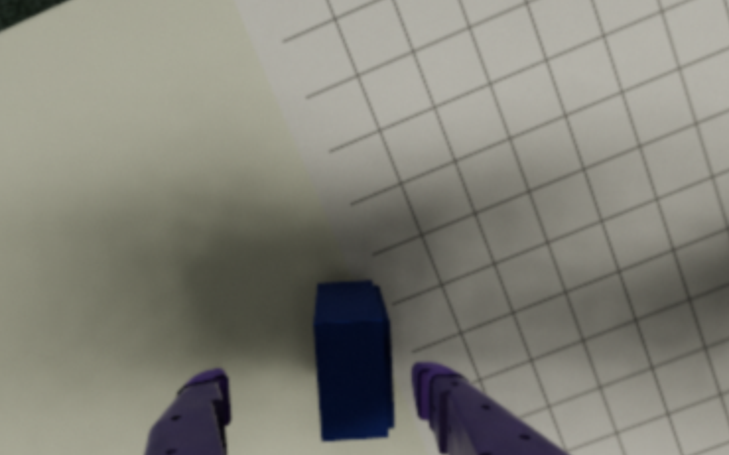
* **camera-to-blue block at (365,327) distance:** 0.11 metres
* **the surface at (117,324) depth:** 0.14 metres
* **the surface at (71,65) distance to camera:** 0.13 metres
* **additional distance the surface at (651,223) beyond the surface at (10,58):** 0.02 metres
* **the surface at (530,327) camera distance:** 0.15 metres
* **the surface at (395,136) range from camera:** 0.14 metres
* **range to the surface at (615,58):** 0.14 metres
